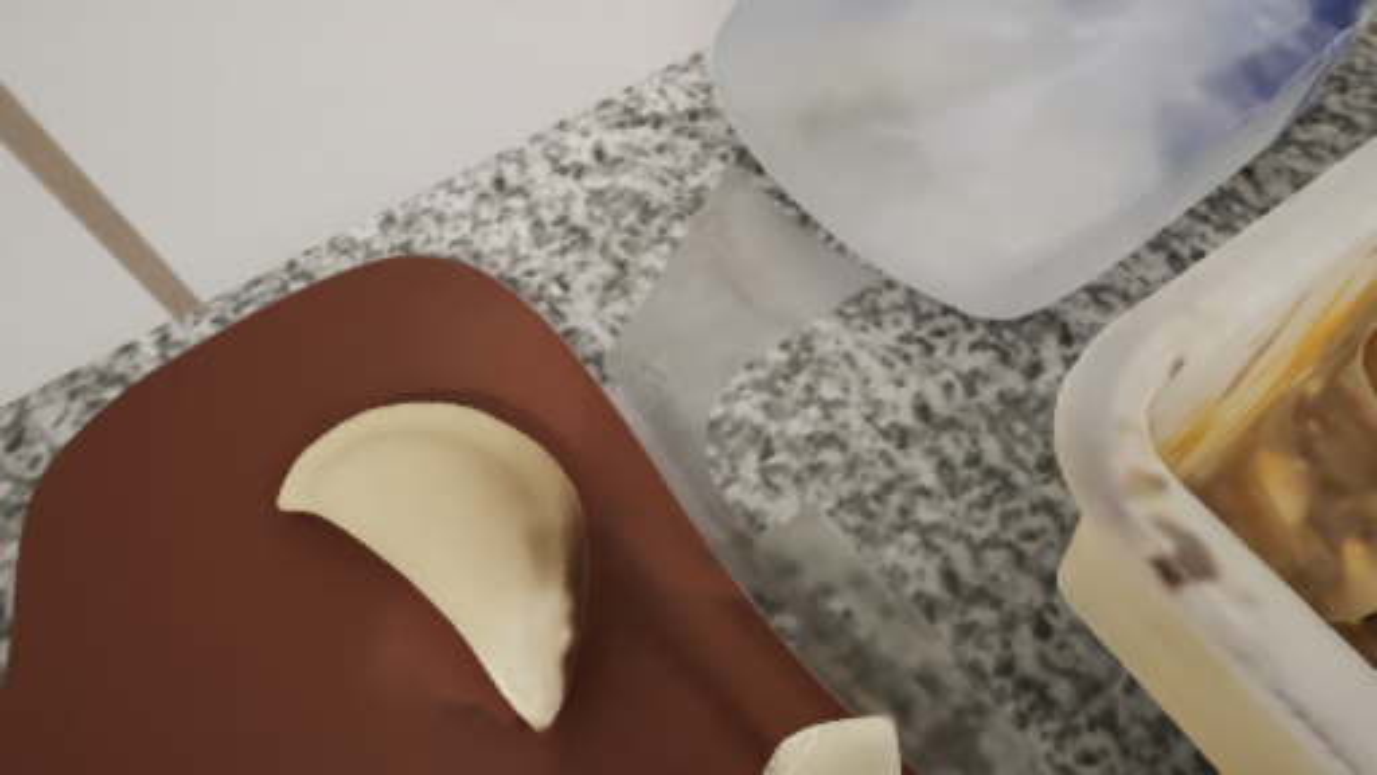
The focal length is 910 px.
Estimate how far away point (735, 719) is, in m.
0.212
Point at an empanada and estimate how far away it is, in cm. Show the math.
Position in the image: (482, 534)
Opposite edges: (424, 591), (545, 452)
Size in the image = √((545 − 424)² + (591 − 452)²) = 184 px
Actual size ≈ 4.5 cm
Distance from the camera = focal length × actual size ÷ size in the image = 910 × 4.5 ÷ 184 = 22.3 cm
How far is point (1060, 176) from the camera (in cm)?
25.3
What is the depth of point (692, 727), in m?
0.212
